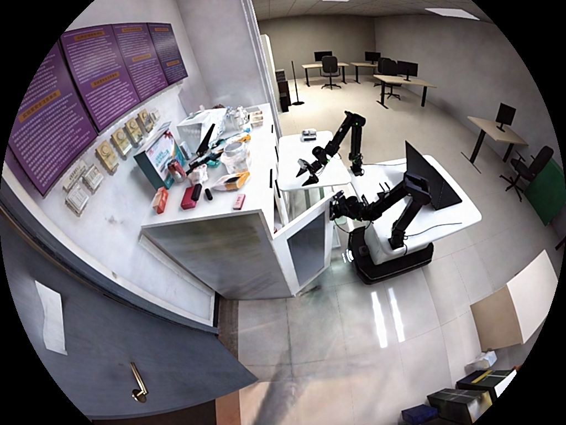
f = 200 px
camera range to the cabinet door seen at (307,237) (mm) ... 1045
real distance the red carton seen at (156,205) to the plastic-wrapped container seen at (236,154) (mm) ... 414
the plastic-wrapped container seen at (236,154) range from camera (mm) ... 744
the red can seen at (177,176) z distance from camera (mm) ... 842
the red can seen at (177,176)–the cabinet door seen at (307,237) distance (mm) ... 739
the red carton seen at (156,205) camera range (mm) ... 725
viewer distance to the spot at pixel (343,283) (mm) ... 1512
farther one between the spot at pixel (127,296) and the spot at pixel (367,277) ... spot at pixel (367,277)
